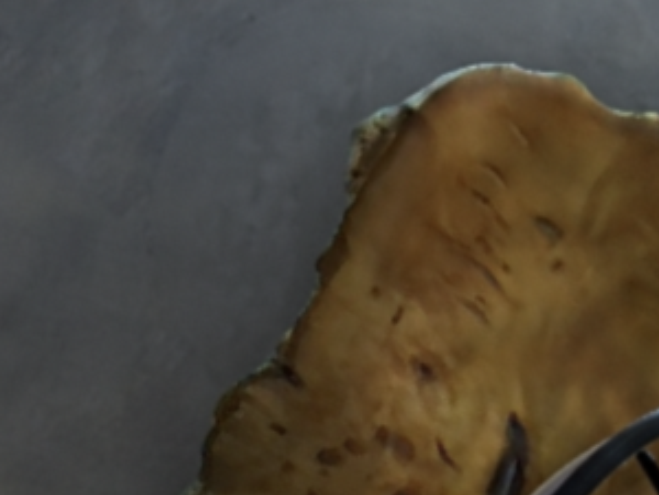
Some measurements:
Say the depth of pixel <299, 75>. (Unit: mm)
230
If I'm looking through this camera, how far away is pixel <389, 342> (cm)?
17.2
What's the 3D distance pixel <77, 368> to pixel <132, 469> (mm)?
27
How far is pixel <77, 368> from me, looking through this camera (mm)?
224
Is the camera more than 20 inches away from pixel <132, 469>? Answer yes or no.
no
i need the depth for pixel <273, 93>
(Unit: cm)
23.0
